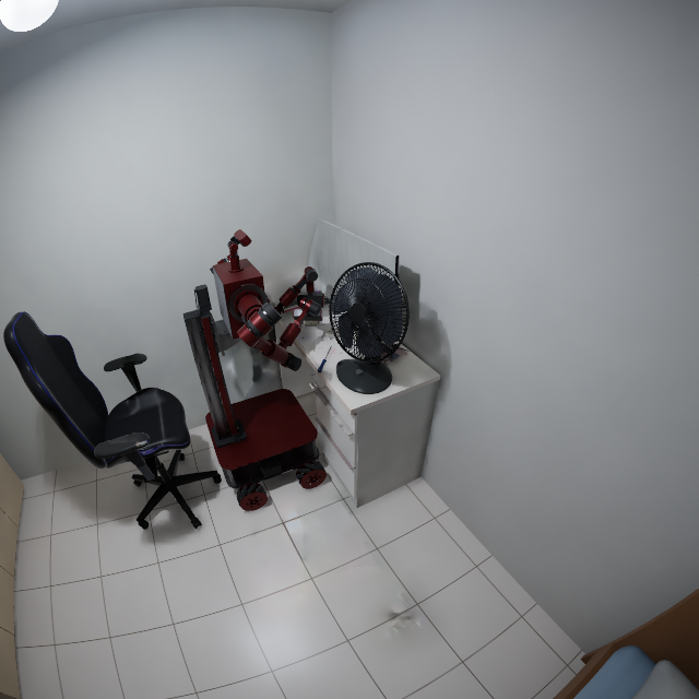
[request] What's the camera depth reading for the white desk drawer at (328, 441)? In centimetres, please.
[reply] 203 centimetres
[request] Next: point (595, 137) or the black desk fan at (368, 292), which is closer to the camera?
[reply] point (595, 137)
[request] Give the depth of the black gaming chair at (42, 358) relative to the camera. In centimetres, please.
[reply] 122 centimetres
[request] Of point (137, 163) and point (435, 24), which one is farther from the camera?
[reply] point (137, 163)
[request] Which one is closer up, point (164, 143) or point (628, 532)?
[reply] point (628, 532)
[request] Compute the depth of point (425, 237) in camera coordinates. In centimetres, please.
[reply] 155 centimetres
